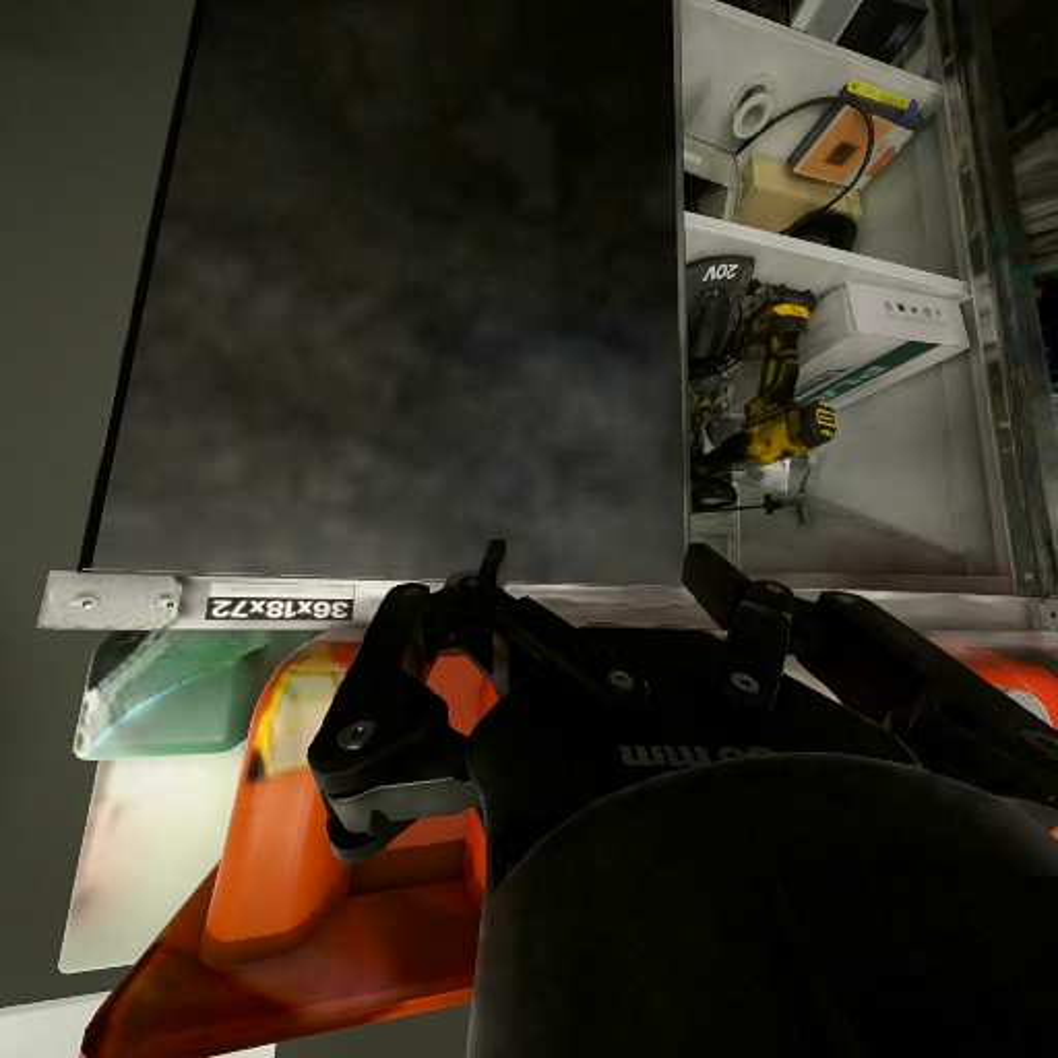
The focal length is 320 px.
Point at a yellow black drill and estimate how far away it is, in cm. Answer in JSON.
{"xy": [778, 439], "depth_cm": 41.0}
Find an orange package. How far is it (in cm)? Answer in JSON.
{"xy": [831, 151], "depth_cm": 50.3}
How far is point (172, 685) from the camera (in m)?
0.21
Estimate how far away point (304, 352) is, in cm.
22.8
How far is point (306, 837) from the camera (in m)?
0.15
